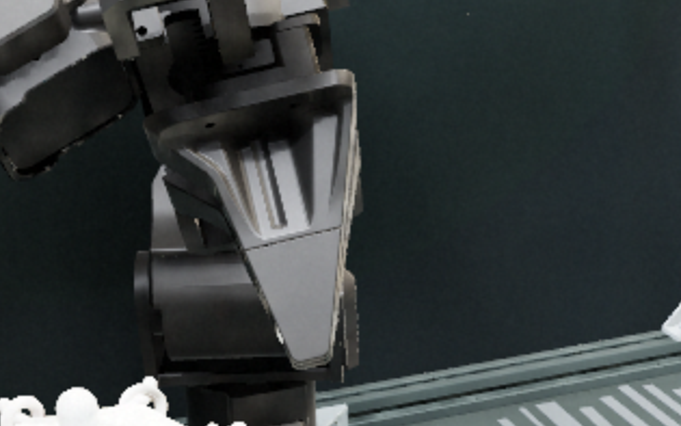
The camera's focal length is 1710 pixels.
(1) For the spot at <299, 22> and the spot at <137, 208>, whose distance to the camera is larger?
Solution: the spot at <137, 208>
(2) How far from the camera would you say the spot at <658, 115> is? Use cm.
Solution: about 96.7cm
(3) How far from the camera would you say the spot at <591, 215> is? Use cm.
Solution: about 97.8cm
